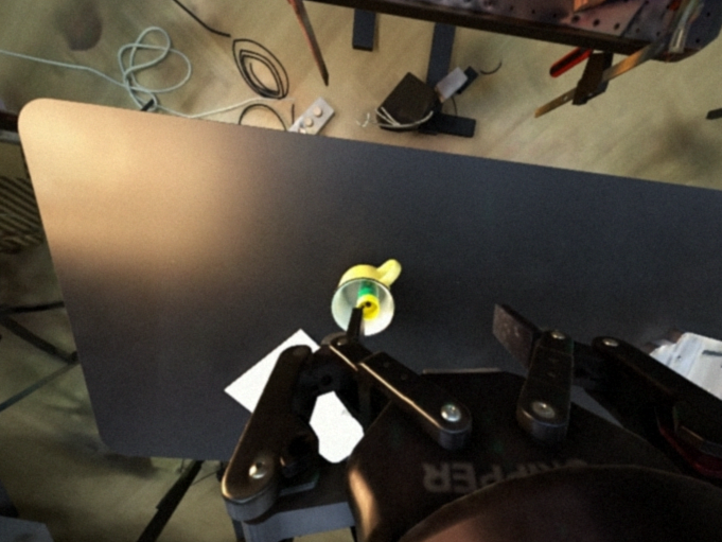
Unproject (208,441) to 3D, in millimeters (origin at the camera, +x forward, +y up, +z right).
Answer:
(564, -371, -324)

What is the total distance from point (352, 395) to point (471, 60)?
4.206ft

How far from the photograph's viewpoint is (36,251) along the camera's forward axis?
126.0 cm

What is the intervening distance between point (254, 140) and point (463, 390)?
421 millimetres

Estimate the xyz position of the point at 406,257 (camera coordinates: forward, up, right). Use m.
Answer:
(0.410, 0.026, 0.087)

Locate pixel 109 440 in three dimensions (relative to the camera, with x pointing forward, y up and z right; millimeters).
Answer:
(574, -363, -532)

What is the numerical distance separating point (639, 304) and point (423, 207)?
46.1 cm

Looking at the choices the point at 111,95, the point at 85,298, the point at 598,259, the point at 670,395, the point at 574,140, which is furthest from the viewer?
the point at 111,95

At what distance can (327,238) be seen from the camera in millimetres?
408

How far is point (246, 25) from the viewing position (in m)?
0.92

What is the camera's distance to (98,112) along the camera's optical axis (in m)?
0.37

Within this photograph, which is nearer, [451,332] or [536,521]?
[536,521]

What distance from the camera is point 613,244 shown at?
0.38 meters

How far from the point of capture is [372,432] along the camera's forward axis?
0.07 m

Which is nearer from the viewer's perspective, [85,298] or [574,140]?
[85,298]

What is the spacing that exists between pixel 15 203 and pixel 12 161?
18.1 cm

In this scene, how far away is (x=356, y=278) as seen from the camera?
0.33 meters

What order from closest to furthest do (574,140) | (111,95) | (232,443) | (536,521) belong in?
(536,521) < (232,443) < (574,140) < (111,95)

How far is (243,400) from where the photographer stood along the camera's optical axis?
0.52 metres

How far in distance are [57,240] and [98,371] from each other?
0.856ft

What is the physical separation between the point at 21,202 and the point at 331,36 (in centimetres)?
153.4

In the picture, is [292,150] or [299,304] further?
[299,304]

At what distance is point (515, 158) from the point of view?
0.99 metres
